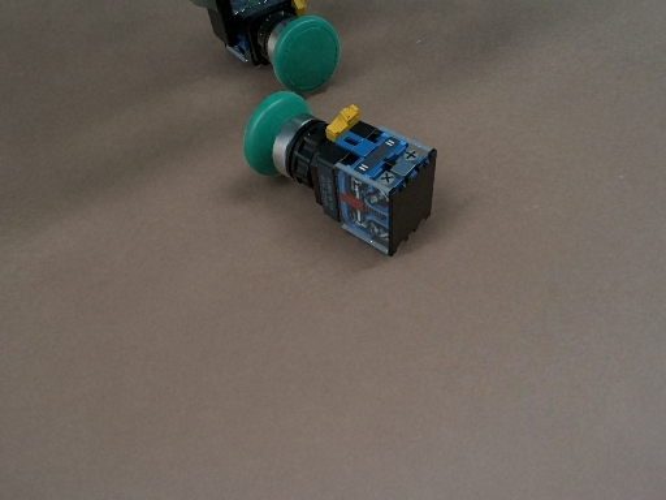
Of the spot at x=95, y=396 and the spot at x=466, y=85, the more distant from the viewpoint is the spot at x=466, y=85.
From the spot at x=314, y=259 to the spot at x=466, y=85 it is 13.6 cm.
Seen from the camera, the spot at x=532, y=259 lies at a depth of 20.0 cm.
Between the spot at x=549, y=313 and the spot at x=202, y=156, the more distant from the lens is the spot at x=202, y=156.
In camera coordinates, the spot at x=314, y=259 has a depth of 21.0 cm.
